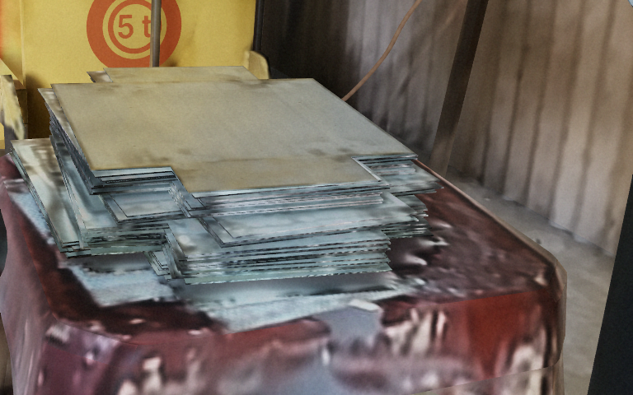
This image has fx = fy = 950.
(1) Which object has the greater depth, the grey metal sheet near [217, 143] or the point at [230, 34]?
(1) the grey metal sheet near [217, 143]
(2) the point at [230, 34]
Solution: 2
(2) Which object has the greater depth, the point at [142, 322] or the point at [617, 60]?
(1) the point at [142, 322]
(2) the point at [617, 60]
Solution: 2
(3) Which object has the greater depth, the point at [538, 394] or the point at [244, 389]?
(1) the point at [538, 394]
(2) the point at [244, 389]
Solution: 1
